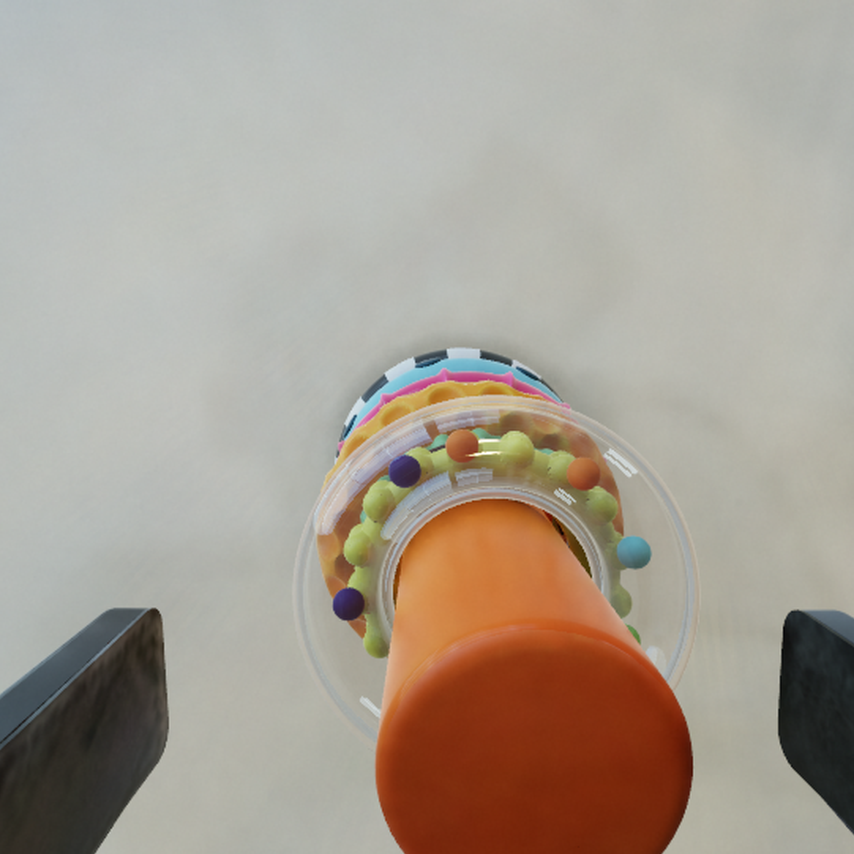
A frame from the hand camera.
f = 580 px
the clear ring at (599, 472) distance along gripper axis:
1.6 centimetres
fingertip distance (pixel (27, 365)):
25.1 centimetres
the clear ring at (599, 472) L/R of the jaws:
right
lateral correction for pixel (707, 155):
right by 11.1 centimetres
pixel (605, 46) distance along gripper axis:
16.6 centimetres
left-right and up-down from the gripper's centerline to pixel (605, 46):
right by 6.6 centimetres, then up by 17.0 centimetres
